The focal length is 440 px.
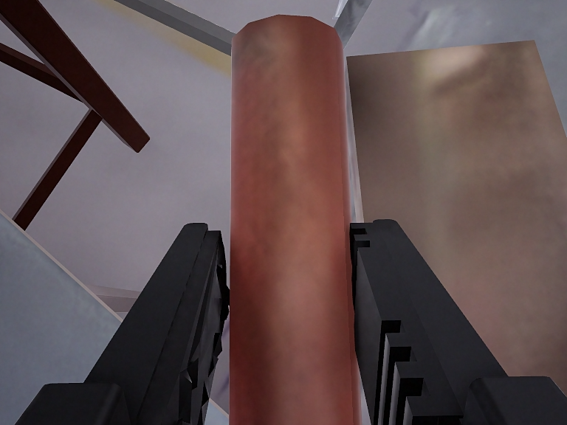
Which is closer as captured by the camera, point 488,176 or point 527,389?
point 527,389

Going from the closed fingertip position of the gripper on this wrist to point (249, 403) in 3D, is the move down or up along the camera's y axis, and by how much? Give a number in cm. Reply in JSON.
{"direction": "down", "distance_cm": 1.7}

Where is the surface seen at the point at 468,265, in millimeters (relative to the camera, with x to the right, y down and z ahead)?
(33, 9, 79)

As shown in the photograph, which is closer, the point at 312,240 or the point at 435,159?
the point at 312,240

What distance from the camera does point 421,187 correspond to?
0.271 ft

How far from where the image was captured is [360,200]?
3.35 inches

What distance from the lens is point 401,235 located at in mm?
64

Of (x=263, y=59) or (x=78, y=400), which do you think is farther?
(x=263, y=59)

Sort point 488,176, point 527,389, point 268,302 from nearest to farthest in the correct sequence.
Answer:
point 527,389 < point 268,302 < point 488,176

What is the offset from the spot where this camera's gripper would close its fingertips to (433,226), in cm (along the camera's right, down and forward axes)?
(2.6, -0.6, 1.0)

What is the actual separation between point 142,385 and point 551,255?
0.237 feet

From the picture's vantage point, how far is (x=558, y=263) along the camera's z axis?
7.8 centimetres

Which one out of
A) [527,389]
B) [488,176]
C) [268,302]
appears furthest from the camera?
[488,176]

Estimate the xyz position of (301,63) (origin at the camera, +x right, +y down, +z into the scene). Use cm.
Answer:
(0.3, -2.3, 6.7)

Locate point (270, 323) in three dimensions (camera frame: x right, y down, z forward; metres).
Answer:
(-0.002, 0.015, 0.060)

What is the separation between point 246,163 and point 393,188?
31 millimetres

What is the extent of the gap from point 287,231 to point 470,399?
34 millimetres

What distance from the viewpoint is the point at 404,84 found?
0.087 meters

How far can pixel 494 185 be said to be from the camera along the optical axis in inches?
3.21

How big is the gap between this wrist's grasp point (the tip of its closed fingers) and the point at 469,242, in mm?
34

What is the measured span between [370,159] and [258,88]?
28mm

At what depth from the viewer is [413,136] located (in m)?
0.085

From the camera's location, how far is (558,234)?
7.9 cm

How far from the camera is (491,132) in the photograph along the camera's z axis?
0.275 ft

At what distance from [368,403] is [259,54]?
52 mm
